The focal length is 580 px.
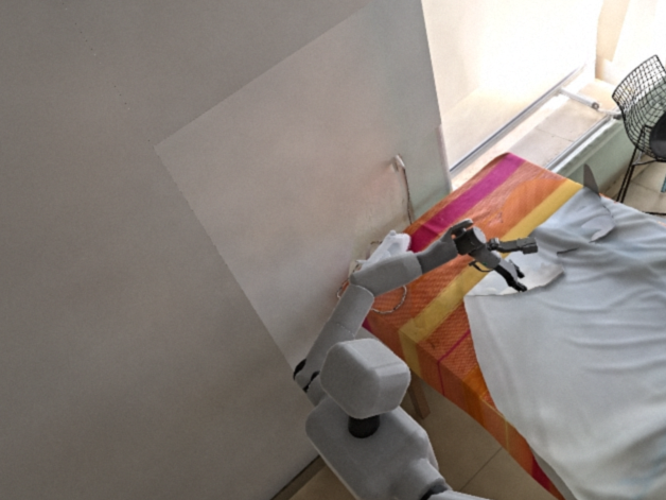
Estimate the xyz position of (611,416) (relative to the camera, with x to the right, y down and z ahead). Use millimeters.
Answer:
(709, 424, 1469)

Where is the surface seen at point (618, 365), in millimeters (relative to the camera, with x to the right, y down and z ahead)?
(769, 311, 1551)

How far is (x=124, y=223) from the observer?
4.756 feet

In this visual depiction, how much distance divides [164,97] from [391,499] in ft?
3.41

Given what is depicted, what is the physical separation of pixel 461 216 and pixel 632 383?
80.1 cm

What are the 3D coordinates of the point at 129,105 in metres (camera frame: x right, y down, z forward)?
(-0.464, -0.329, 1.320)

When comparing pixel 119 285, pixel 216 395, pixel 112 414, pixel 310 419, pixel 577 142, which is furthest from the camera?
pixel 577 142

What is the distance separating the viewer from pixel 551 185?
6.733ft

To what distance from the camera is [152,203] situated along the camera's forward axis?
1471 millimetres

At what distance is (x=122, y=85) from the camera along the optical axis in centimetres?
128.8

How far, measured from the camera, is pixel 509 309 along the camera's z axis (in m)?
1.76

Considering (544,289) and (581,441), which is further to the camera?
(544,289)

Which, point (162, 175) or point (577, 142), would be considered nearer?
point (162, 175)

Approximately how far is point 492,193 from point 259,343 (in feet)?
3.26

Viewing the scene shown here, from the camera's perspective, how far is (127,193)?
1.42 metres

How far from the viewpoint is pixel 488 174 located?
217.5 centimetres

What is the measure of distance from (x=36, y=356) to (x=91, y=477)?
1.748 ft

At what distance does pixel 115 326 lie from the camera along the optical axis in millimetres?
1576

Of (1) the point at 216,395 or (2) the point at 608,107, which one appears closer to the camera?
(1) the point at 216,395

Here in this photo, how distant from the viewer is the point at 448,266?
1936 mm

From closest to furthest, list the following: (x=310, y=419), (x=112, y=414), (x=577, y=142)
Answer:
(x=310, y=419)
(x=112, y=414)
(x=577, y=142)

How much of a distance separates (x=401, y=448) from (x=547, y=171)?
51.37 inches

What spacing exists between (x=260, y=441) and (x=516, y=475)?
1.06 m
